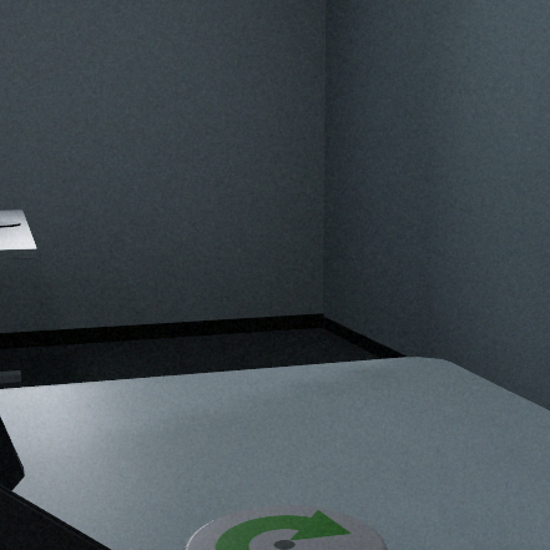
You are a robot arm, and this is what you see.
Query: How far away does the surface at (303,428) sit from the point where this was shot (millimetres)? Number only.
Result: 919
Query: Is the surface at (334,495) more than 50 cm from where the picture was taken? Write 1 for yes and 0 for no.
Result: 1
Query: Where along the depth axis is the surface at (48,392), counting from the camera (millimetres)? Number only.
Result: 1063
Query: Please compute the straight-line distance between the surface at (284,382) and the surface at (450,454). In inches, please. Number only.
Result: 12
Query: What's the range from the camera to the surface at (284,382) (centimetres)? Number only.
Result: 110
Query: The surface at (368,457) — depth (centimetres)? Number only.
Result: 83
